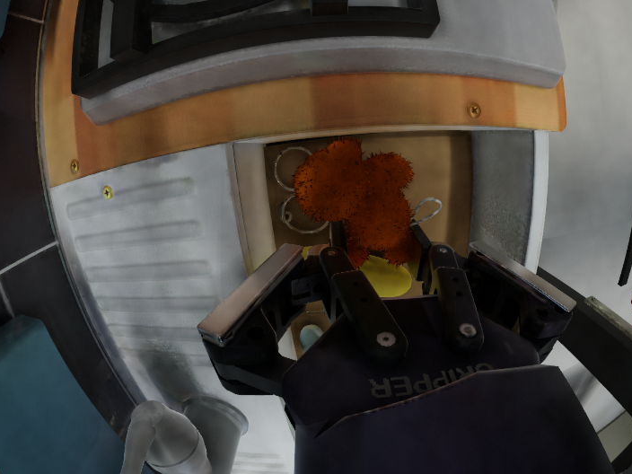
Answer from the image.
Would you say the orange fuzzy toy at pixel 387,219 lies more than 8.8 inches from where the camera is?
No.

Is the surface at 163,11 or the grey faucet lever at pixel 176,451 the nearer one?
The surface at 163,11.

Q: distance between the surface at 230,19 and the orange fuzzy toy at pixel 387,219? Round it.
4 inches.

Is the surface at 627,209 nearer to the point the photo was taken from than the surface at 260,282?
No.

Distance of the surface at 575,218 from the lens? Round it.
27 inches.

Can you tell how much farther the camera is from the surface at 451,240 than from the surface at 230,19? Round it.
5 inches.

Would you say the surface at 460,367 sits under 2 inches away from the camera?
No.

How long would a straight line from the grey faucet lever at pixel 176,451 to the surface at 451,240 be? Round it.
9 inches.

